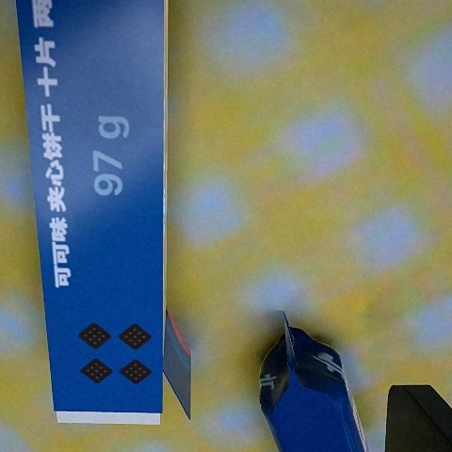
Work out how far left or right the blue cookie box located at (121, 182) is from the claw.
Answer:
1.5 centimetres left
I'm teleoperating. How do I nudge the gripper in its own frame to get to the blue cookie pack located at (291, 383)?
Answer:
5.4 centimetres right, 5.7 centimetres down and 16.0 centimetres forward
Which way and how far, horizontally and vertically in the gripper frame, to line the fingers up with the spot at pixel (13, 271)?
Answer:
6.8 centimetres left and 1.5 centimetres down
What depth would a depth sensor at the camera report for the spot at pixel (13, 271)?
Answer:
roughly 33.9 centimetres
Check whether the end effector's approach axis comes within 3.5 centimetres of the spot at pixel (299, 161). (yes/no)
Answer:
no
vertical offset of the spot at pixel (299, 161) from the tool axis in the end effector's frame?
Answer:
3.7 centimetres up
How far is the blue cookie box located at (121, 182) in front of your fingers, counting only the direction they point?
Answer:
roughly 12.1 centimetres
